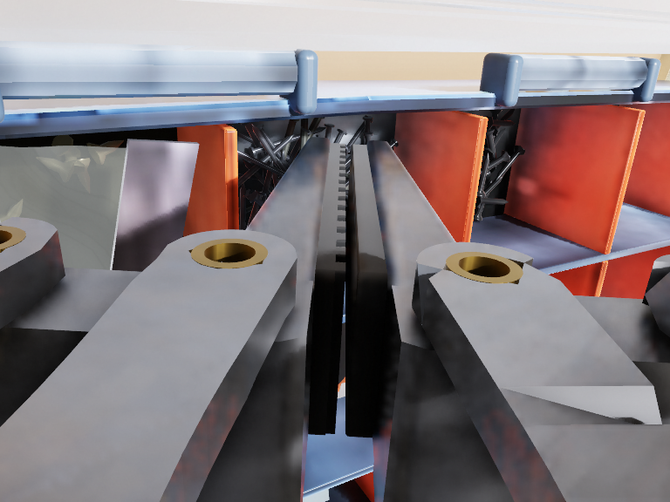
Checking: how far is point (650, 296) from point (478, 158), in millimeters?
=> ~86 mm
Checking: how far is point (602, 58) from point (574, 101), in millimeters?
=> ~12 mm
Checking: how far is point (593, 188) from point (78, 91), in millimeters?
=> ~144 mm
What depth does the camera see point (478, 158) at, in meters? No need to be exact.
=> ~0.13 m
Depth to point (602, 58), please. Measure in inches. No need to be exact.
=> ~5 in
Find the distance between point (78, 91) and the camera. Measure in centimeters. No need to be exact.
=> ~8 cm
